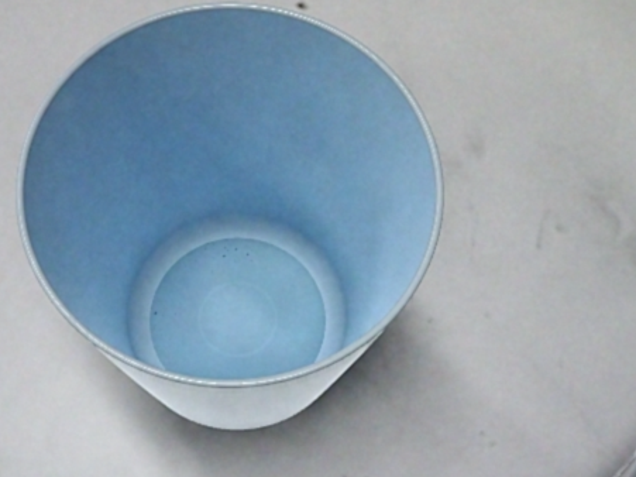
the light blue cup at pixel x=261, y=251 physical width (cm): 8
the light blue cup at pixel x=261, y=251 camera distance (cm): 26
